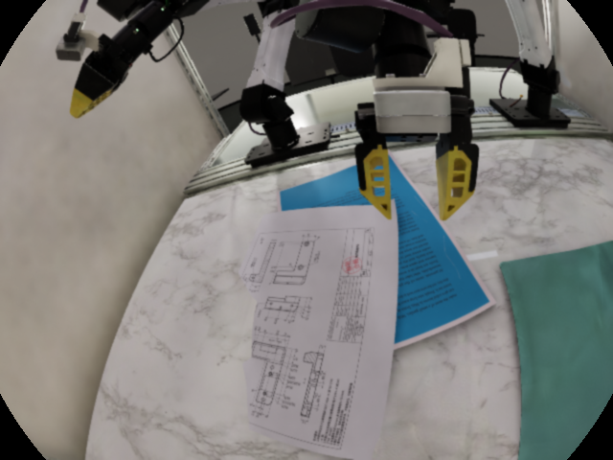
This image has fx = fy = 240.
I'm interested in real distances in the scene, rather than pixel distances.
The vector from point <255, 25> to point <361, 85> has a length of 32.8 in.
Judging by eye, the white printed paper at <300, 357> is 8.4 in from the camera.
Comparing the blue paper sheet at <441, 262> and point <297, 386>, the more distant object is the blue paper sheet at <441, 262>.
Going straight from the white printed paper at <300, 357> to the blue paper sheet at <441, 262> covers 7.0 in.
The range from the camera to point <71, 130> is 11.0 in.
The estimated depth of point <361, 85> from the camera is 28.8 in.
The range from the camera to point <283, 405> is 7.2 in.
